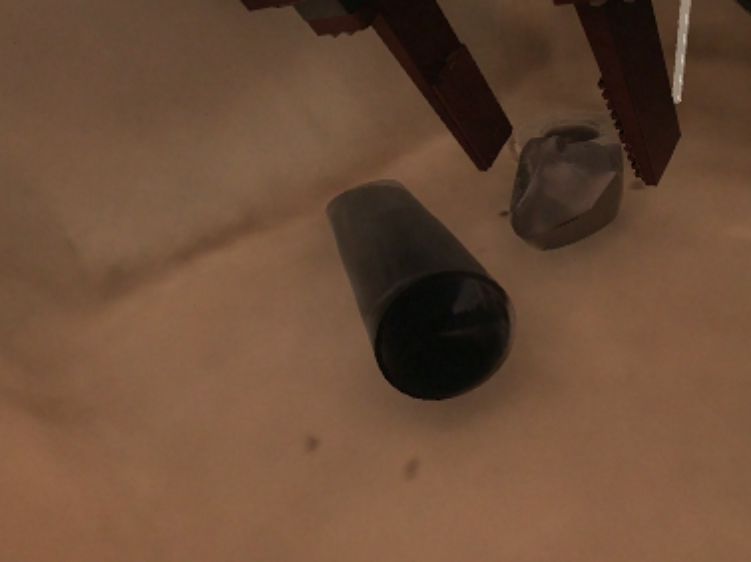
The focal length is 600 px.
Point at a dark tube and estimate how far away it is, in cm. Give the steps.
Position in the image: (403, 272)
Endpoints: (358, 308), (481, 265)
Apparent size = √((481 − 358)² + (308 − 265)²) = 130 px
Actual size ≈ 3.2 cm
Depth = focal length × actual size / apparent size = 600 × 3.2 / 130 = 14.8 cm
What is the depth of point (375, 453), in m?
0.148
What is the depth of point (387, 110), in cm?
27.6
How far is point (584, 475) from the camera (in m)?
0.137
